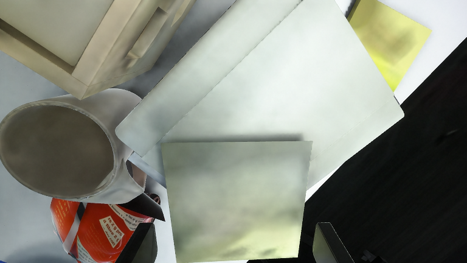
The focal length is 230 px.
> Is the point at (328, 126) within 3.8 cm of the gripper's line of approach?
nope
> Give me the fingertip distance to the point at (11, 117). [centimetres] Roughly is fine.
The separation between the fingertips and the point at (11, 117) measures 16 cm.
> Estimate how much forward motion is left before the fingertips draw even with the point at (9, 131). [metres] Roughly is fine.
The approach-axis offset between the TCP and the point at (9, 131) is 0.04 m.
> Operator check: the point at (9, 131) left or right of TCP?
Aligning the TCP with the point at (9, 131) requires a shift to the left.
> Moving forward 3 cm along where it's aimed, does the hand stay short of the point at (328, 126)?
nope
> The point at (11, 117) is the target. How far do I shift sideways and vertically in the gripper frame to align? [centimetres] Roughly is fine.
To line the gripper up with the point at (11, 117) in its own frame, it should move 15 cm left and 5 cm up.
